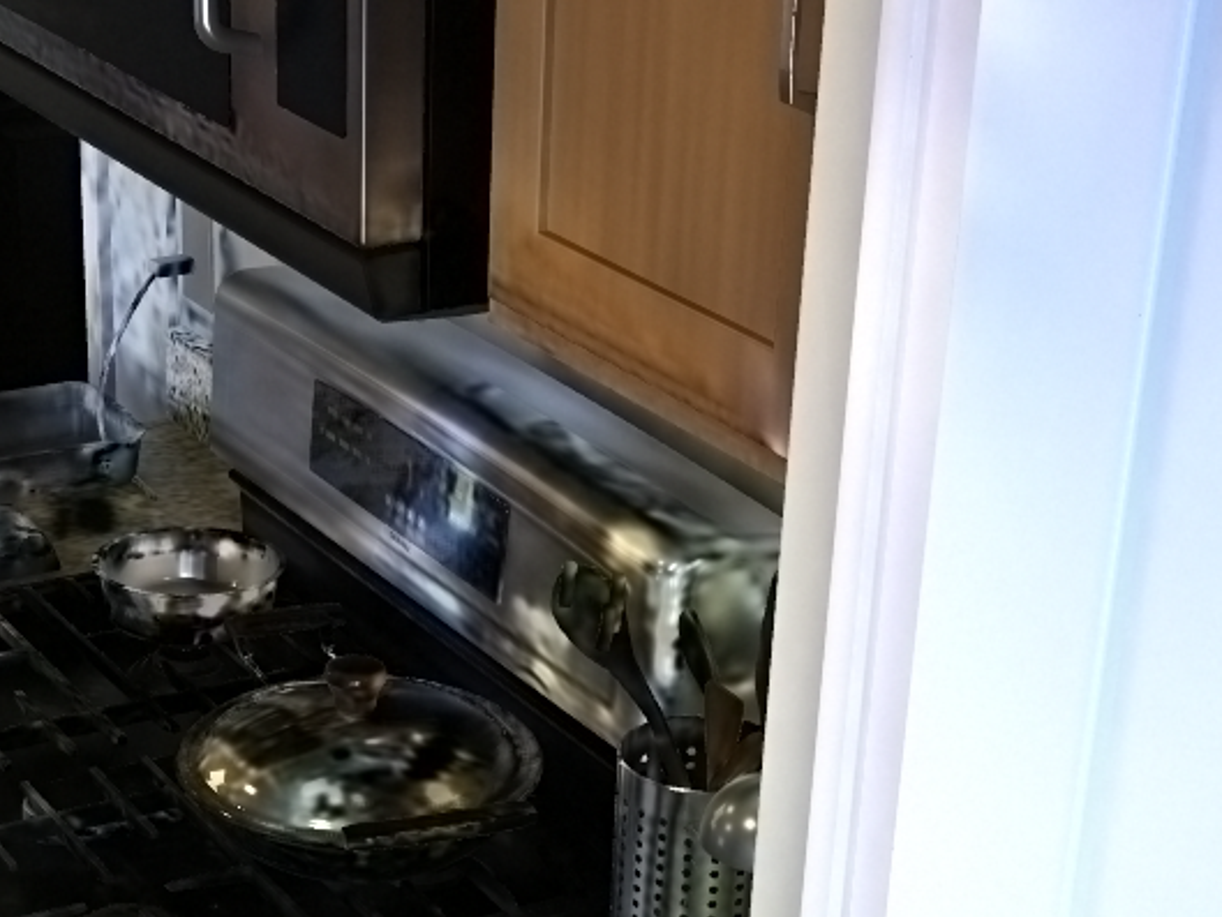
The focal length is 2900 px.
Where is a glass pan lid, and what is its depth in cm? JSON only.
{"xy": [282, 777], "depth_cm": 209.8}
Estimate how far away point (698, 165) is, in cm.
159.6
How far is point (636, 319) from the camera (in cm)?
167.1
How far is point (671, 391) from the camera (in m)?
1.655
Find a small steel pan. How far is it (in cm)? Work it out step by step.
Position in the image: (190, 580)
Endpoints: (102, 585), (277, 585)
Apparent size = 277 − 102 = 175 px
Physical size ≈ 15.2 cm
Depth = focal length × physical size ÷ apparent size = 2900 × 15.2 ÷ 175 = 251.9 cm
